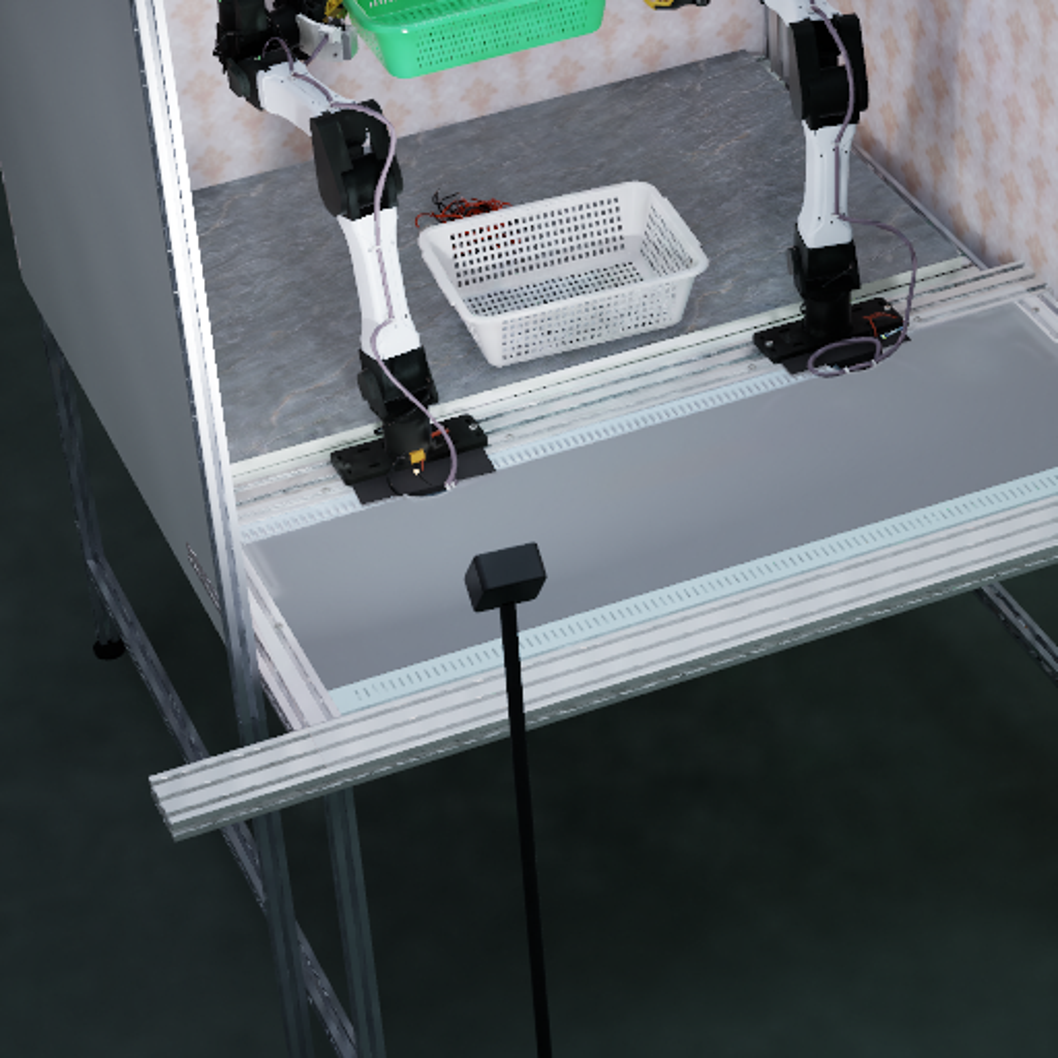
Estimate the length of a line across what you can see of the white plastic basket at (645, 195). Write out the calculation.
Real size ≈ 35.6 cm
Edges: (448, 300), (698, 241)
Size in the image = √((698 − 448)² + (300 − 241)²) = 257 px
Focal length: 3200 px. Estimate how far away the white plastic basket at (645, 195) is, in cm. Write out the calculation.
Depth = focal length × real size ÷ size in the image = 3200 × 35.6 ÷ 257 = 443.3 cm
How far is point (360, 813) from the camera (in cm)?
479.3
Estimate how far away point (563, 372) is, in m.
4.317
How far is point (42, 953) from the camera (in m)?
4.592
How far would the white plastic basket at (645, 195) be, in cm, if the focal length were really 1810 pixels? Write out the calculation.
Depth = focal length × real size ÷ size in the image = 1810 × 35.6 ÷ 257 = 250.7 cm
